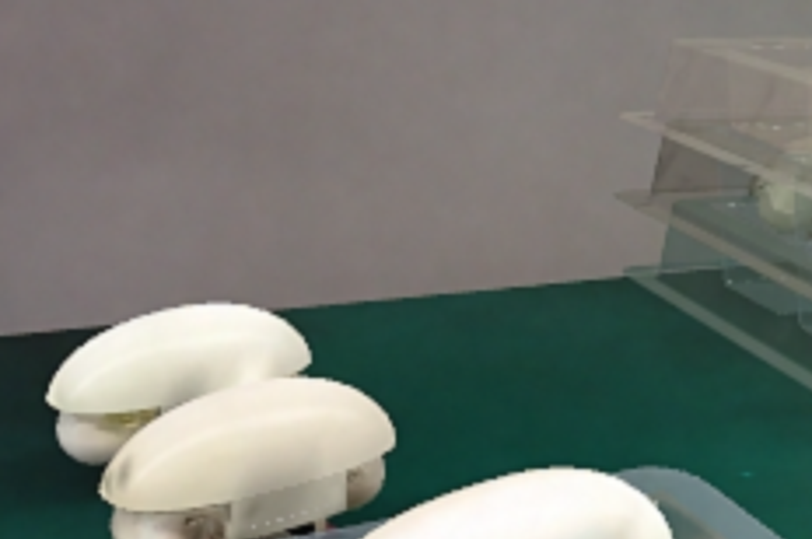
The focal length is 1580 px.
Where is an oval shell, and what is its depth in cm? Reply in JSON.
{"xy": [285, 432], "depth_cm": 29.2}
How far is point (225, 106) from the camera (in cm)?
121.6
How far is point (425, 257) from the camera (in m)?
1.321
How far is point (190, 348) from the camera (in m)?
0.332
